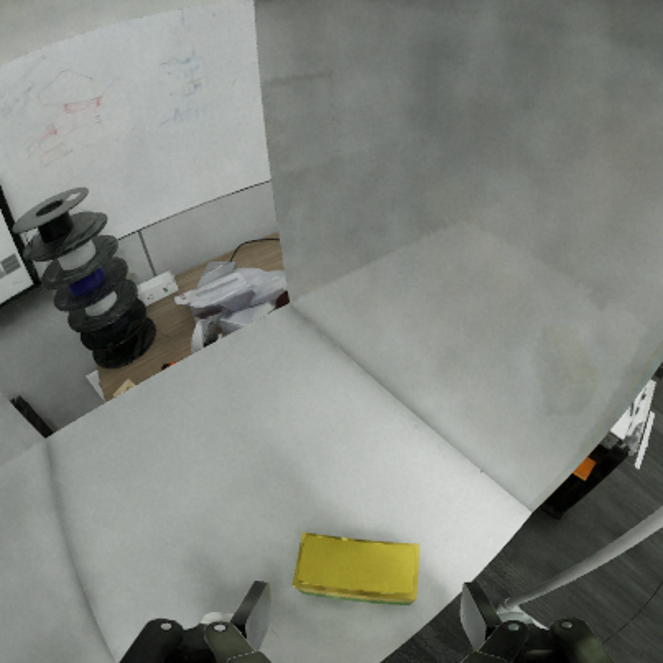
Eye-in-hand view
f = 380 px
Query: Q: lateral offset of the point at (324,180) from the end effector's fingertips.
Result: 2.7 cm left
Query: Before approaching the yellow block at (367,566), how far must I move horizontally and vertically to be lined up?
Result: 0.0 cm right, 0.5 cm up
Query: How much reach is still needed along the approach axis to get level with the yellow block at (367,566)?
Result: approx. 1.6 cm
Query: What distance along the pointing axis separates the jaws from the point at (106,571)?
Result: approx. 3.6 cm
Query: how far in front of the tool tip is the point at (324,180), along the approach
Result: approx. 5.3 cm
Query: Tell me how much farther the gripper must advance to line up with the point at (491,525).
Result: approx. 6.9 cm
